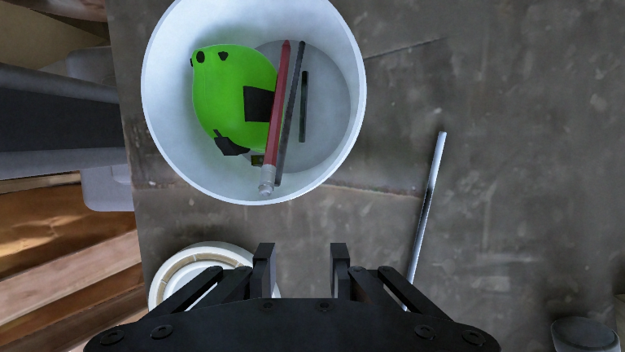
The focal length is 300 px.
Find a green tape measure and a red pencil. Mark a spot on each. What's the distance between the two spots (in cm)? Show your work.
Green tape measure: pixel (218, 97), depth ≈ 16.7 cm
Red pencil: pixel (270, 170), depth ≈ 15.5 cm
Offset in the image plane ≈ 5.0 cm
Depth offset = 16.7 - 15.5 = 1.2 cm
Total distance = √(offset in the image plane² + depth offset²) = √(5.0² + 1.2²) = 5.1 cm
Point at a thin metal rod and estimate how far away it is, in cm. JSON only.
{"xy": [283, 147], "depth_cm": 18.1}
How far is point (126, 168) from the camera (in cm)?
85.7
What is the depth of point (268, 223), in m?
0.24
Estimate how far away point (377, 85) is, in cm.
22.1
